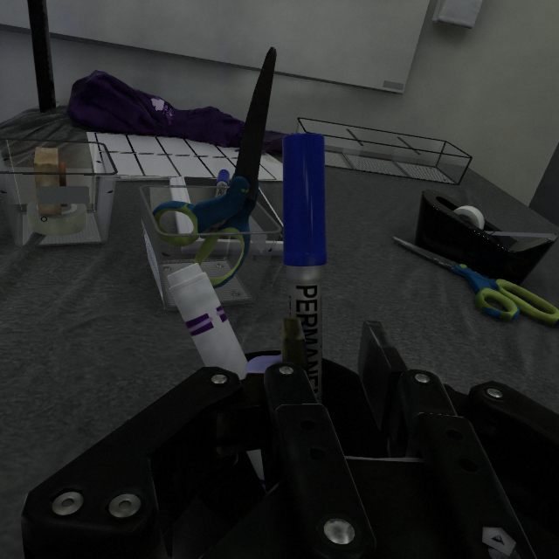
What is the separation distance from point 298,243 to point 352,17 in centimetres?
86.8

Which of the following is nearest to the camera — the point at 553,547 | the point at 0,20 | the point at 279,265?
the point at 553,547

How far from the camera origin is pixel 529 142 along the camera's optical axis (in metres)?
1.025

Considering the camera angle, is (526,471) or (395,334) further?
(395,334)

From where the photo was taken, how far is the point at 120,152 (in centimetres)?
69.5

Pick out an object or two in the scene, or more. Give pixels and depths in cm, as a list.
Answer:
- empty clear divided tray [430,152]: 83.3 cm
- purple umbrella [148,113]: 78.7 cm
- white marker [205,327]: 15.7 cm

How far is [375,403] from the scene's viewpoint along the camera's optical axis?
0.486 ft

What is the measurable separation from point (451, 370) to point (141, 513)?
33.7 cm

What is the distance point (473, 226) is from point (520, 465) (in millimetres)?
456

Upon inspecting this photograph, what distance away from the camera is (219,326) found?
15.8 cm

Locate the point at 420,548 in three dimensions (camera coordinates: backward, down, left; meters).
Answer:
(-0.077, 0.046, -0.024)

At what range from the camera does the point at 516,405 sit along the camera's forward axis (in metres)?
0.117

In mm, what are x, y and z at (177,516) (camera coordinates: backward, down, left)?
(-107, 57, 24)

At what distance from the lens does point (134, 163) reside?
2.169ft

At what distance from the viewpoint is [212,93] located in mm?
918

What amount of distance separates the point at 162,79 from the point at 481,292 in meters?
0.741

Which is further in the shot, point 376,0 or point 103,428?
point 376,0

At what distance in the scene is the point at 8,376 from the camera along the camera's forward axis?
0.939 feet
